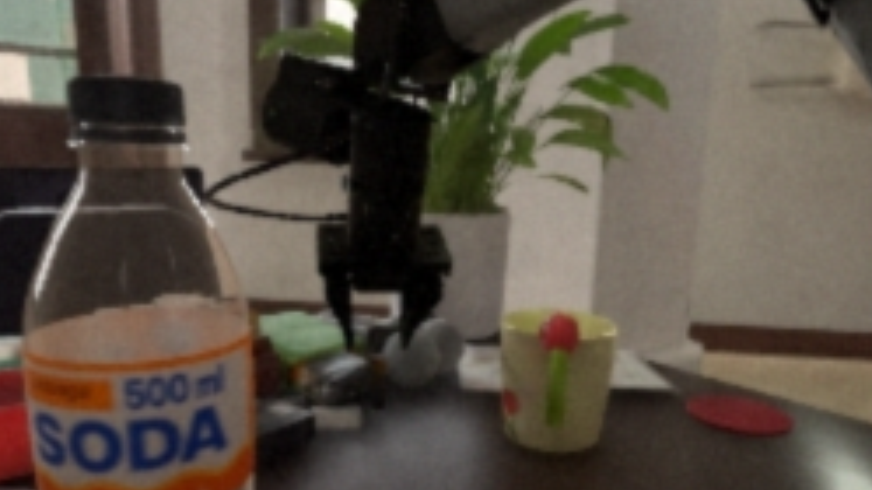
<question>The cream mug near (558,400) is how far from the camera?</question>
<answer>451 mm</answer>
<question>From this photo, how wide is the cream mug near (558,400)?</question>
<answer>81 mm</answer>
